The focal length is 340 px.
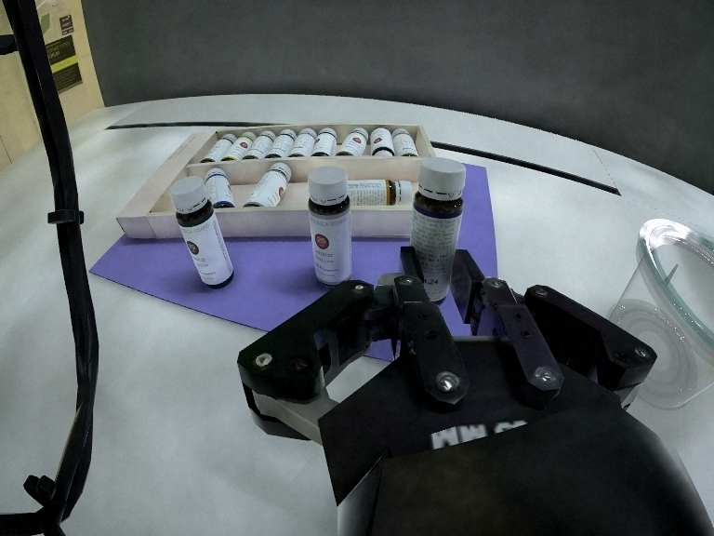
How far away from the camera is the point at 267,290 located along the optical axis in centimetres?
22.0

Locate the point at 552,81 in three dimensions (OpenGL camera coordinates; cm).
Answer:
(31.7, 30.2, -42.6)

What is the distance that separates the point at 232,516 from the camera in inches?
4.75

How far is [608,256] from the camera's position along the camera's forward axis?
24.7 cm

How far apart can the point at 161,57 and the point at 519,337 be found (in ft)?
2.940

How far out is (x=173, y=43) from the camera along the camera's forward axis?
1.873ft

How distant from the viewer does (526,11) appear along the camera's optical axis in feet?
1.199

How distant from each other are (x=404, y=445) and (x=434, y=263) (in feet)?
0.361

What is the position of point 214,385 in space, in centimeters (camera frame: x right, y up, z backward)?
(-8.1, -6.6, -17.1)

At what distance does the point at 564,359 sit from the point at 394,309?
68 mm

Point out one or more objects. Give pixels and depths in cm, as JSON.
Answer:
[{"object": "white bottle", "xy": [334, 264], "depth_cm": 20.6}]

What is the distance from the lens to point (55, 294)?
21.6 cm

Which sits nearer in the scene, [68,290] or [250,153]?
[68,290]

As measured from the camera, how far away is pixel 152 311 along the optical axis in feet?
0.683

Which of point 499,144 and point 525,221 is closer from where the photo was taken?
point 525,221

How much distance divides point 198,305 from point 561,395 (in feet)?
0.692

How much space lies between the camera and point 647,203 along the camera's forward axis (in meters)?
0.321

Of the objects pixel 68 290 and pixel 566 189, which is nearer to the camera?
pixel 68 290
